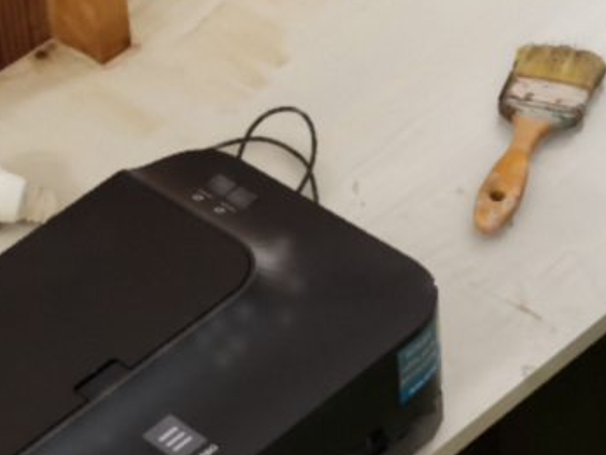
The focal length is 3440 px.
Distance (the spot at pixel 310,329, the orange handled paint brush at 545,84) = 0.4m
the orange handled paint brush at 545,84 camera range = 2.5m
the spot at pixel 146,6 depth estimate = 2.6m
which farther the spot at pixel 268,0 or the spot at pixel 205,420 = The spot at pixel 268,0
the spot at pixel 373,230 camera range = 2.4m
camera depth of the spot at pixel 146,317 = 2.2m
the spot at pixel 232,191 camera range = 2.3m
